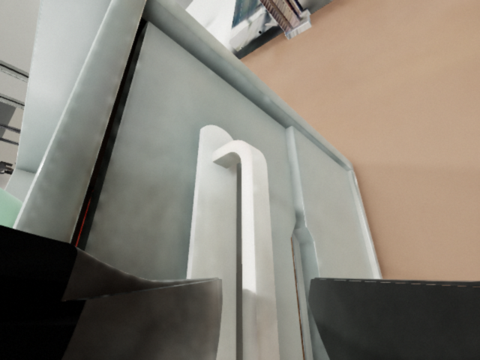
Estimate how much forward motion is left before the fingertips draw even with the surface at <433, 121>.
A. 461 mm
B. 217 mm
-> B
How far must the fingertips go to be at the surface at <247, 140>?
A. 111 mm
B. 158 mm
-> A
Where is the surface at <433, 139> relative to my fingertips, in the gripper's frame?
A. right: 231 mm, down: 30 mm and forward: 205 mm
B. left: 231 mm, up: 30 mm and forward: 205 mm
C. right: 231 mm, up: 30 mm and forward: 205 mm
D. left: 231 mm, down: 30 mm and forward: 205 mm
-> C
